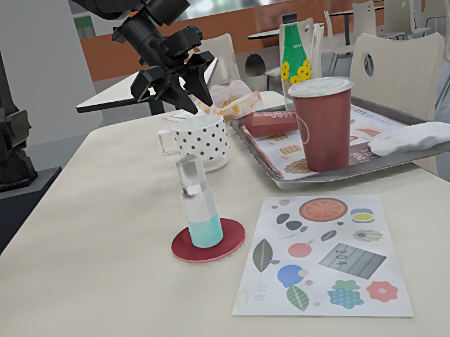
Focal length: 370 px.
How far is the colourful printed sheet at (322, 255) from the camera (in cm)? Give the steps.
Actual span ≈ 14.4 cm
Edges: (248, 255), (396, 255)
Span in pixels = 396 - 248 = 148 px
Distance = focal length * actual span / span in pixels = 370 * 14.4 / 148 = 36.0 cm
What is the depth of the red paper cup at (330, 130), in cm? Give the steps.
Actual span ≈ 6.9 cm
Edges: (300, 135), (350, 128)
Span in pixels = sqrt((350 - 300)^2 + (135 - 128)^2) = 50 px
Distance = focal length * actual span / span in pixels = 370 * 6.9 / 50 = 51.1 cm
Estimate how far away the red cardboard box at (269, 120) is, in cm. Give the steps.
Actual span ≈ 4.6 cm
Edges: (268, 111), (272, 135)
Span in pixels = sqrt((272 - 268)^2 + (135 - 111)^2) = 24 px
Distance = focal length * actual span / span in pixels = 370 * 4.6 / 24 = 70.9 cm
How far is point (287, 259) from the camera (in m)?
0.376
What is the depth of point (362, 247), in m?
0.370
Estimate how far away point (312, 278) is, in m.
0.343
